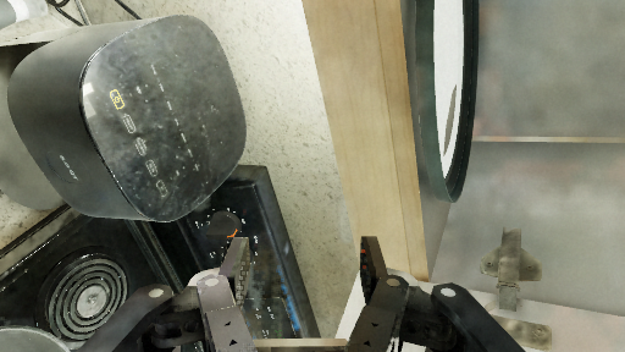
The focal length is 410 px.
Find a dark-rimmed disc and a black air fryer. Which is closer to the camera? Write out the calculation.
Dark-rimmed disc: pixel (436, 53), depth ≈ 35.1 cm
Black air fryer: pixel (140, 157), depth ≈ 52.2 cm
Comparison: 35.1 < 52.2
Answer: dark-rimmed disc
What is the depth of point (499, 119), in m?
0.555
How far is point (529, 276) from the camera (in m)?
0.364
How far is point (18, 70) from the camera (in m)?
0.505
